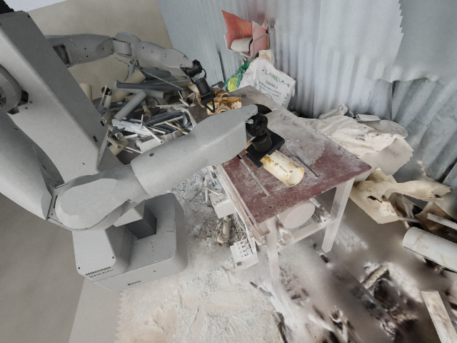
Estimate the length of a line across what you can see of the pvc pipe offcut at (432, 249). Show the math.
Actual size ≈ 10.0 cm
Endpoints: (428, 259), (438, 236)
Apparent size = √((438 − 428)² + (259 − 236)²) = 25 px
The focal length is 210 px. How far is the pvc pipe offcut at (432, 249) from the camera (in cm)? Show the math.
Distance = focal length × actual size ÷ apparent size = 210 × 10.0 ÷ 25 = 84.0 cm
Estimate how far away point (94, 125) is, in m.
0.81
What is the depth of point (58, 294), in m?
1.36
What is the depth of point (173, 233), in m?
1.24
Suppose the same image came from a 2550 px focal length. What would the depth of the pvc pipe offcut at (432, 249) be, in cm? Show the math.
Distance = focal length × actual size ÷ apparent size = 2550 × 10.0 ÷ 25 = 1020.0 cm
